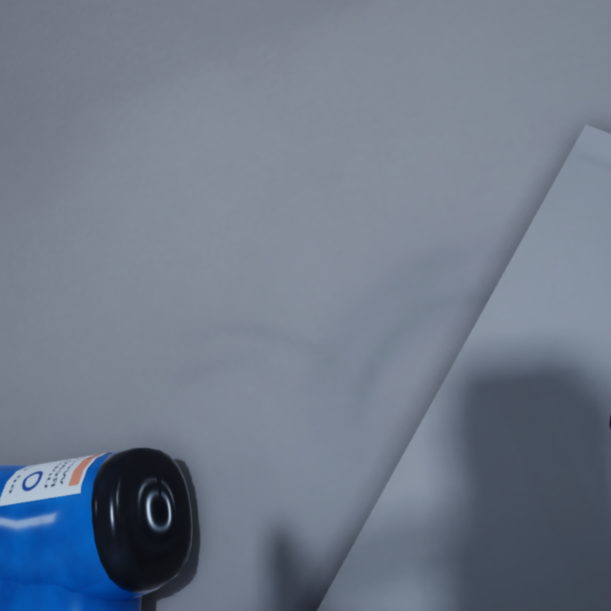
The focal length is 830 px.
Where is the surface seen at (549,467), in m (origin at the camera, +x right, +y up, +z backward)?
(0.061, -0.041, -0.211)

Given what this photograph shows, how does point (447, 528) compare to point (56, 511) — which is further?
point (56, 511)

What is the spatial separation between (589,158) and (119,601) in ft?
0.61

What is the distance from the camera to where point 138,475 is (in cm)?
24.7

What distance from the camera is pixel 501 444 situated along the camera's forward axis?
0.715ft

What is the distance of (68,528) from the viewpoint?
242 mm

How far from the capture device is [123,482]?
0.24 meters

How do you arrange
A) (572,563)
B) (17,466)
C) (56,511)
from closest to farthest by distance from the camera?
(572,563) < (56,511) < (17,466)

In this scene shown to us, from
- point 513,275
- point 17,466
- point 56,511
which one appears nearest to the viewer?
point 513,275

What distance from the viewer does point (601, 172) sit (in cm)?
22.1

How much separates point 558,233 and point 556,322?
0.02 metres

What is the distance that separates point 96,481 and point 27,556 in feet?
0.11

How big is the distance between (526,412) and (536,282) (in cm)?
3.4

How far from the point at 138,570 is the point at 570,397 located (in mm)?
129

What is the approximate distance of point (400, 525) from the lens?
0.740 feet

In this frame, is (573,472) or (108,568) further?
(108,568)

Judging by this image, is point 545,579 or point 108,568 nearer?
point 545,579

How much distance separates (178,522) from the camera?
0.841ft

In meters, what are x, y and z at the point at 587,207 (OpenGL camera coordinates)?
(0.074, 0.026, -0.220)

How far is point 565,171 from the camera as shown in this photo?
0.738 feet

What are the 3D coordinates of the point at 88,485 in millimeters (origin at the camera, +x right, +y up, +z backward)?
(-64, -53, -244)

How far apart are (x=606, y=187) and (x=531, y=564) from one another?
0.10 m

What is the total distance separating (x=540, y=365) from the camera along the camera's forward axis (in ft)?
0.71
